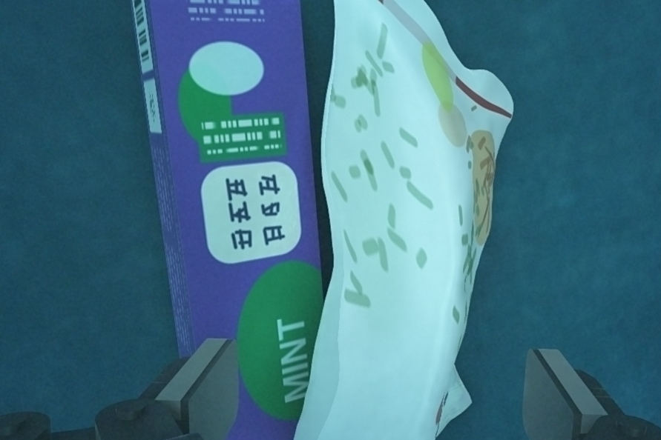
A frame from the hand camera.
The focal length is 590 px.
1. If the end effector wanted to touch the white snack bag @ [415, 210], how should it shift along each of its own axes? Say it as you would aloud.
Right ten millimetres, up thirty-eight millimetres and forward forty-one millimetres
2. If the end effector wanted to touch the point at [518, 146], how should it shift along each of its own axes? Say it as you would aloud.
Right sixty-six millimetres, up fifty-four millimetres and forward one hundred forty-nine millimetres
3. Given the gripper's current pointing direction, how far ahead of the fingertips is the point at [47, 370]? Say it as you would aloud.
Eighty-four millimetres
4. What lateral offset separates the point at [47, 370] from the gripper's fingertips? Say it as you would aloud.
Left one hundred thirty-nine millimetres
